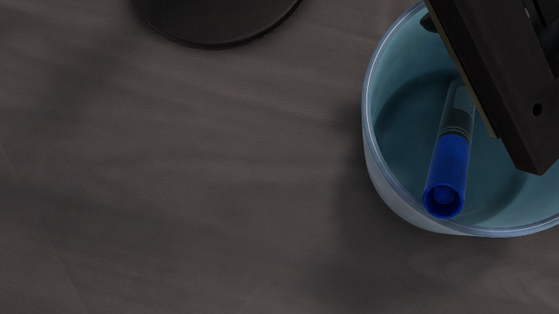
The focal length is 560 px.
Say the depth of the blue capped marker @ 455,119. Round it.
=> Roughly 23 cm from the viewpoint.
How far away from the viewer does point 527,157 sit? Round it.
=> I'd estimate 9 cm.
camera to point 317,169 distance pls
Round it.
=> I'd estimate 31 cm.
